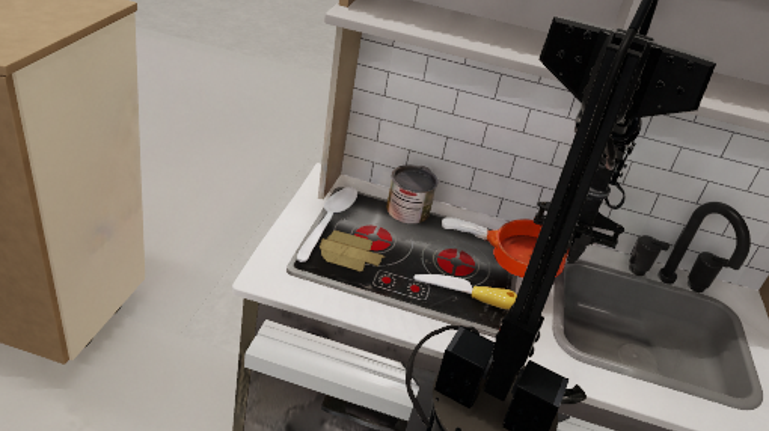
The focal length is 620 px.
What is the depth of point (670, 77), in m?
0.389
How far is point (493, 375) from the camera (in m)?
0.462
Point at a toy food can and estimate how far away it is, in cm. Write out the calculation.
Location: (407, 183)
Edge pixels: (408, 222), (416, 165)
Apparent span = sqrt((416 - 408)**2 + (222 - 165)**2) = 58 px
True span ~ 8.4 cm
Distance from the camera = focal length * true span / apparent span = 620 * 8.4 / 58 = 89.8 cm
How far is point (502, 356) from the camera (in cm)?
45.5
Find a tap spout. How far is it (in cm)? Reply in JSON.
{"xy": [698, 217], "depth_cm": 79.0}
